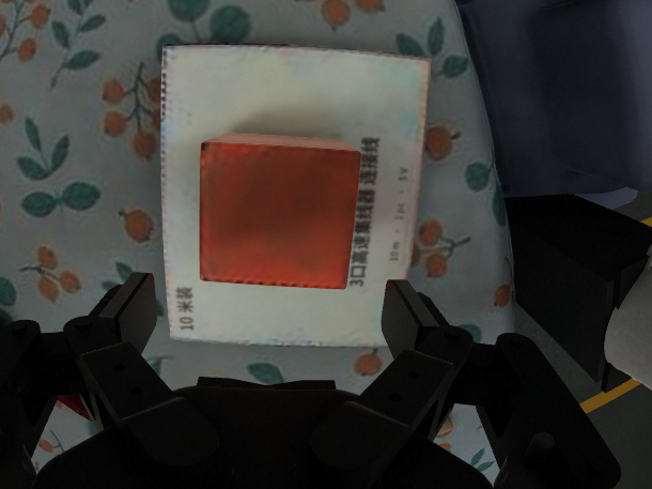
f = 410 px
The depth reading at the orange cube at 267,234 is 7.6 in.
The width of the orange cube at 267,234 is 2.8 in.
